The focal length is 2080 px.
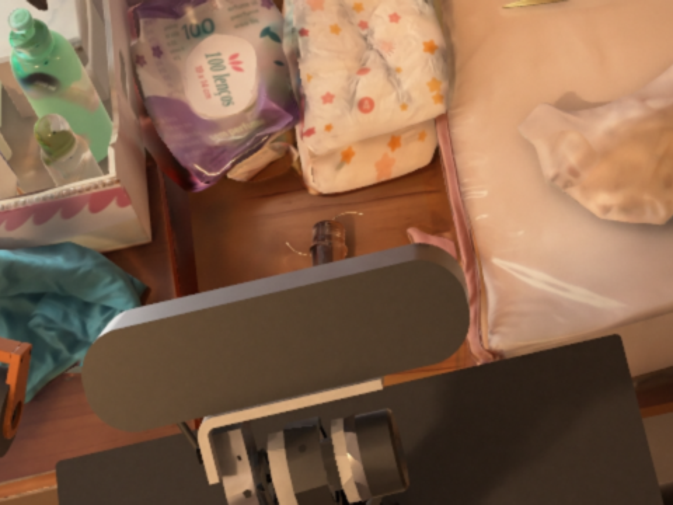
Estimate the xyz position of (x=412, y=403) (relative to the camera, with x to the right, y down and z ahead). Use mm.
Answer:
(36, 71, 973)

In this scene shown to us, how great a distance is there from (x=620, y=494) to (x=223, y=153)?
892 mm

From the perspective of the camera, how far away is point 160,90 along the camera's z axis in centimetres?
182.9

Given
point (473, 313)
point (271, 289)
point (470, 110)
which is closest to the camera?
point (271, 289)

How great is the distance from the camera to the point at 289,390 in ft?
2.67

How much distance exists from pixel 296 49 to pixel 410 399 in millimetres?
831

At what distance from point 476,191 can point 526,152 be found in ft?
0.18

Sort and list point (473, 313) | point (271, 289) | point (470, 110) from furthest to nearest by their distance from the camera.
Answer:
point (470, 110)
point (473, 313)
point (271, 289)

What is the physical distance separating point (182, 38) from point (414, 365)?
1.09 metres

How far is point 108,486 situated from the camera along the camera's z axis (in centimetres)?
98.3

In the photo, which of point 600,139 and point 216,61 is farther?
point 216,61

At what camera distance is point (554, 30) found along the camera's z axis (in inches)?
69.27

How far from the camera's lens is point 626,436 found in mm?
944

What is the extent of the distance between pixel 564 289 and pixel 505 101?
0.20 meters

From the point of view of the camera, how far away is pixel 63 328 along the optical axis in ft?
5.59

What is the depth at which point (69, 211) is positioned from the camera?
171.9 centimetres

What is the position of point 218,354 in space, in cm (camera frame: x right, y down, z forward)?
(-4.6, 4.0, 81.4)

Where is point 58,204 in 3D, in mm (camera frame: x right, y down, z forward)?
(-228, -40, 1708)

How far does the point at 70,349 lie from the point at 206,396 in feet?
2.99

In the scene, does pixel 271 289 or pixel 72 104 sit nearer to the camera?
pixel 271 289

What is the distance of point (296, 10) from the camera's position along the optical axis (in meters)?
1.78

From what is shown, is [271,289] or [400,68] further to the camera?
[400,68]

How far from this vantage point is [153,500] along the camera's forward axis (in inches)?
38.39
